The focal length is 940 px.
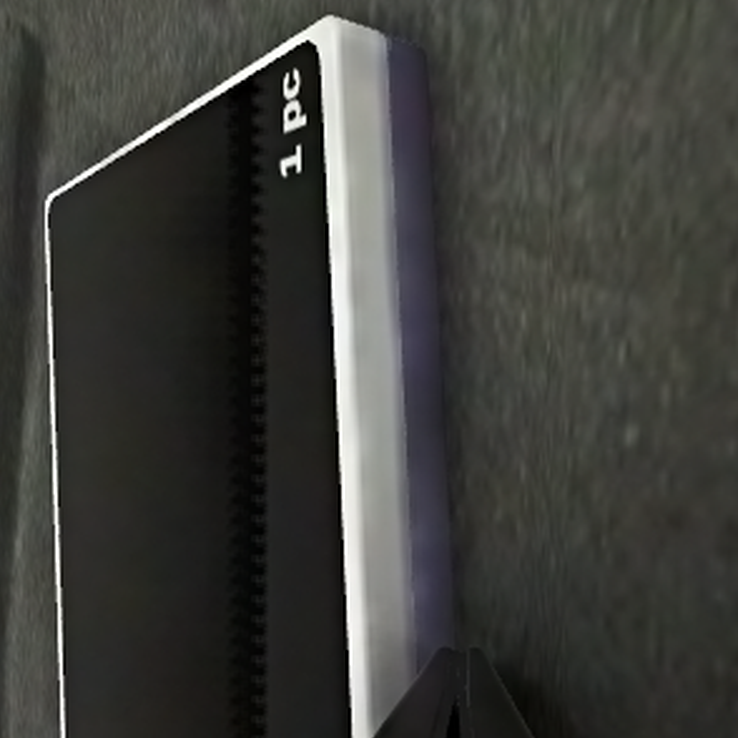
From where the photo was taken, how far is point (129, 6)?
0.216 meters

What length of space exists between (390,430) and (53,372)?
0.343 feet

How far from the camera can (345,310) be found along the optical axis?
4.79 inches

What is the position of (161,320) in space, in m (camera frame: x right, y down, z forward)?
(-0.034, -0.008, 0.163)

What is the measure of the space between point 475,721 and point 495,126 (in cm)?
7.5

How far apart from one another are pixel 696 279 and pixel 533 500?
35mm

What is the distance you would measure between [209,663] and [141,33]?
135mm

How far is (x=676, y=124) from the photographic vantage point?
0.323ft

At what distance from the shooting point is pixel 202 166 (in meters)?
0.152

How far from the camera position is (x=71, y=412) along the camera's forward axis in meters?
0.195

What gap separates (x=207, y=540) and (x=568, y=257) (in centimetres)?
7.5

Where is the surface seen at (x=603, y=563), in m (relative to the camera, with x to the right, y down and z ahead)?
(0.027, 0.022, 0.105)

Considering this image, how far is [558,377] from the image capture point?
11.1 cm

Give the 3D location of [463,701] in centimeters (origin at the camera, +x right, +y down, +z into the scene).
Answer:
(1.0, 3.4, 9.3)

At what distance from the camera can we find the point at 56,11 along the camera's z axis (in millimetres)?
246

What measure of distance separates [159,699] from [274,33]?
0.380ft

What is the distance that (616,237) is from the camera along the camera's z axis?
0.105 m

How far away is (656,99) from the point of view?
0.331 feet
